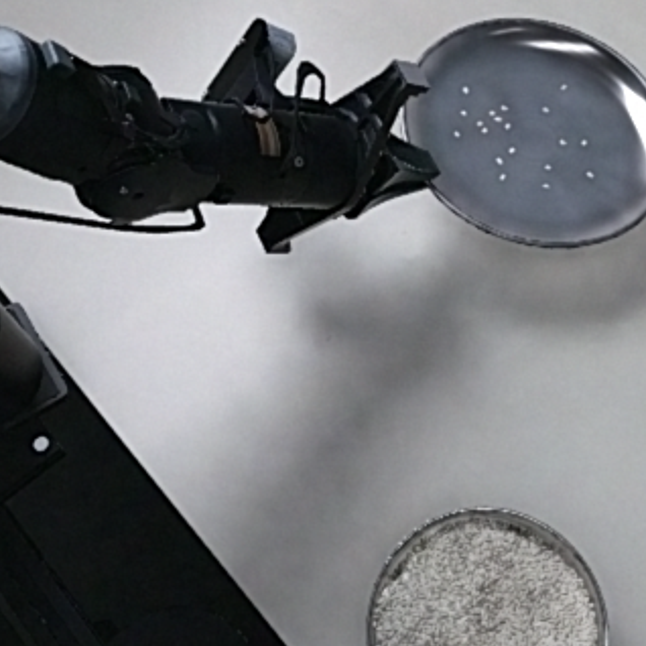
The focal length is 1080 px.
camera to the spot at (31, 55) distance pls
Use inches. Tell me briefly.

Roughly 19.1 in.

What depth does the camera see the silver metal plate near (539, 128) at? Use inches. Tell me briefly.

Looks like 30.0 in.

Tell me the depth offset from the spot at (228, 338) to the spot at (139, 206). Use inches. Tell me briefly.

Around -7.4 in, I think.

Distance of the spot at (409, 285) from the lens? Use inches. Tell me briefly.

The depth is 30.2 in.

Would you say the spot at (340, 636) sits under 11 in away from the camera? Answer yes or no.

no

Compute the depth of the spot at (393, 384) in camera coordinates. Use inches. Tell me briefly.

Somewhere near 29.0 in.

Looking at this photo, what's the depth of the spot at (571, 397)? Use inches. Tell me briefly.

It's 28.5 in away.

